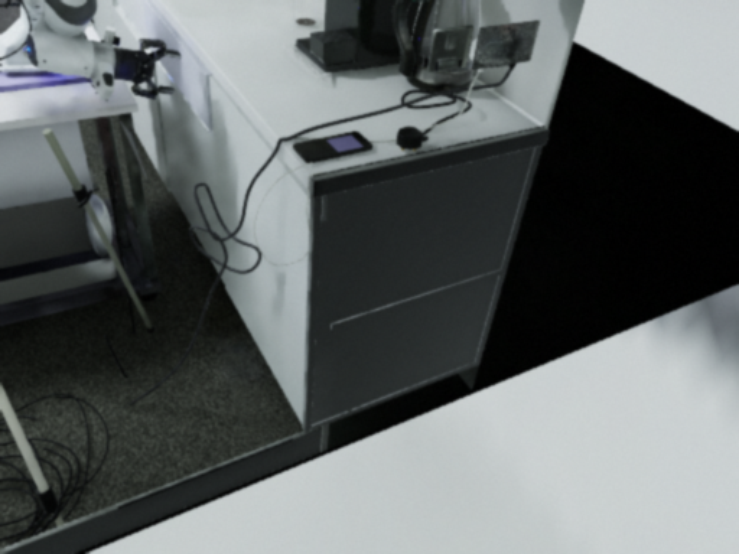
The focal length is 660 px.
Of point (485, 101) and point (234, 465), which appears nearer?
point (485, 101)

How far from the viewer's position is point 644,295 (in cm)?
248.5

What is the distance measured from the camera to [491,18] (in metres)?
1.54

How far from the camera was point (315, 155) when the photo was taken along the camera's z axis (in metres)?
1.28

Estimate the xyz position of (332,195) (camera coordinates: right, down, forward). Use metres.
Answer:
(-0.071, -0.158, 1.283)

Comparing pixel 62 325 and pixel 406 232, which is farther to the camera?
pixel 62 325

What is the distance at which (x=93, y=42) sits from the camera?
5.081ft

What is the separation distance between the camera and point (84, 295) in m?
2.13

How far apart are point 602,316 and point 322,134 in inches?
56.65

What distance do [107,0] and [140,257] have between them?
3.549ft

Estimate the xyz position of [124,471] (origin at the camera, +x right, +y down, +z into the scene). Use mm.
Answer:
(-644, 511, 1740)

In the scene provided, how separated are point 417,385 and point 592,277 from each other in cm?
102.5

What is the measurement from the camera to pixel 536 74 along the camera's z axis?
1.46 meters

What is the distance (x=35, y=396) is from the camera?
189.6cm

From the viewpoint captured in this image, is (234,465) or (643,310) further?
(643,310)

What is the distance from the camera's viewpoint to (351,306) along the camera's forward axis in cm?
151.8

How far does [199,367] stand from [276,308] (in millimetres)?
496
